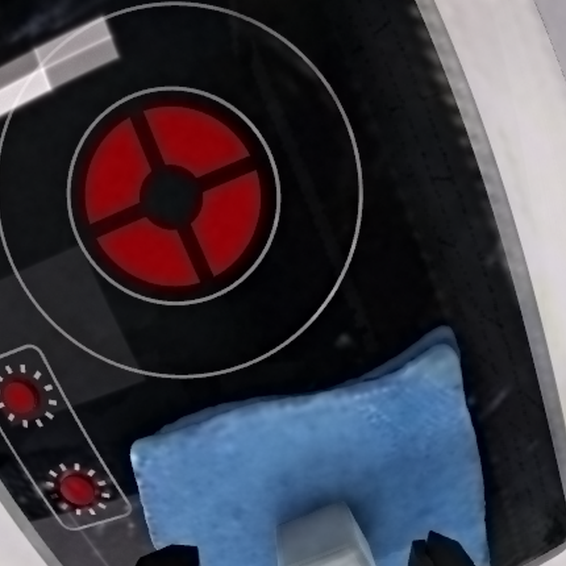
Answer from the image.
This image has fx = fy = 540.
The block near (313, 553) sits 14 cm from the camera.
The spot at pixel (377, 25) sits 14 cm from the camera.
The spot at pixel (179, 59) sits 14 cm from the camera.
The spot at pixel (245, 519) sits 16 cm from the camera.
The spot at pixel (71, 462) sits 16 cm from the camera.
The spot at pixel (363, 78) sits 14 cm from the camera.
